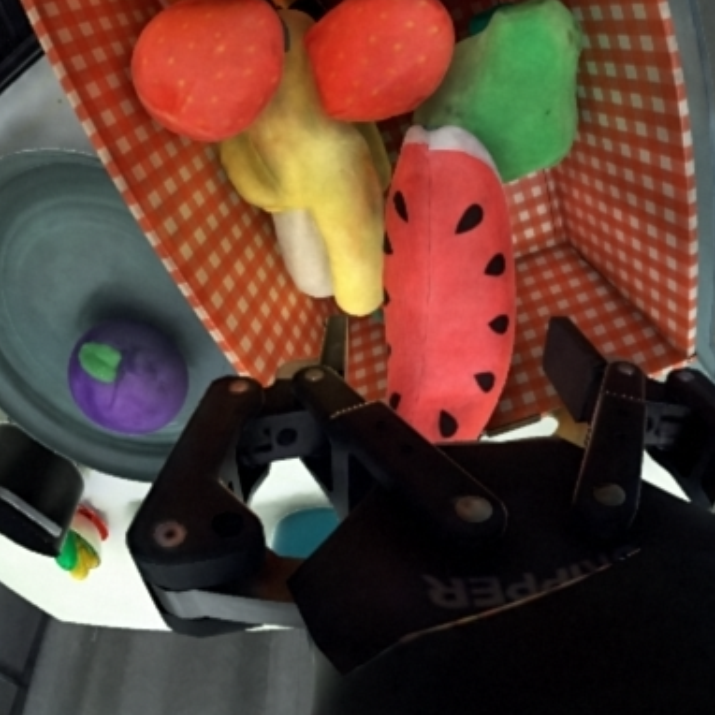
Which has the larger depth value, the spot at x=66, y=266 or the spot at x=624, y=100? Format: JSON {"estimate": "spot at x=66, y=266"}
Is the spot at x=2, y=25 or the spot at x=337, y=64 the nearer one? Format: JSON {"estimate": "spot at x=337, y=64"}
Say the depth of the watermelon toy seen at x=433, y=272. Use cm. Format: JSON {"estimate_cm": 15.9}
So how far away from us is the spot at x=369, y=380 in this picture (cm)? Format: JSON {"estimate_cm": 23.8}
